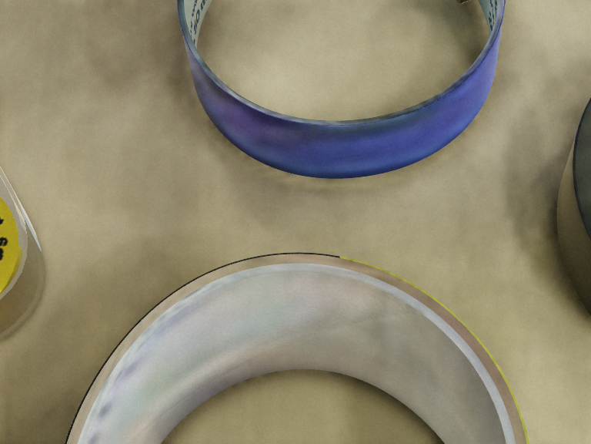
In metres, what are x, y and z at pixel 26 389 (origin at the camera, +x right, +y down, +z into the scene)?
(-0.064, 0.040, 0.264)

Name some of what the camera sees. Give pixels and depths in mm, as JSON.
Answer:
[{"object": "blue tape", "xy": [302, 150], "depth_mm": 273}]

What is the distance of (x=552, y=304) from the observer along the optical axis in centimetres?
26.7

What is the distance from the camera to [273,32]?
31.0 centimetres

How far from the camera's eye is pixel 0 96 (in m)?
0.30

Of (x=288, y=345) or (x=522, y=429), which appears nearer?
(x=522, y=429)

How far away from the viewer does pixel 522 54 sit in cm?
30.2

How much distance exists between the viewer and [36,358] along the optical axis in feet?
0.88

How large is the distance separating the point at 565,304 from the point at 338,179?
0.213 ft

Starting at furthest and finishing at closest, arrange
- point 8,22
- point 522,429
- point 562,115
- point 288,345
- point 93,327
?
point 8,22 → point 562,115 → point 93,327 → point 288,345 → point 522,429

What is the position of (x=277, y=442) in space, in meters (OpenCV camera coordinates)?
(-0.004, 0.050, 0.254)

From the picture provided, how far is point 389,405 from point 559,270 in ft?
0.18

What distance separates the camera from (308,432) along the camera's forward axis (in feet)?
0.84

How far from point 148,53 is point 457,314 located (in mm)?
114

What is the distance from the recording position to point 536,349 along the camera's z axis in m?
0.26

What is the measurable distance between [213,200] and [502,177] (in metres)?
0.07

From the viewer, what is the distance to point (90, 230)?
28.3cm

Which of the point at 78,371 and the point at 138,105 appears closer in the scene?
the point at 78,371
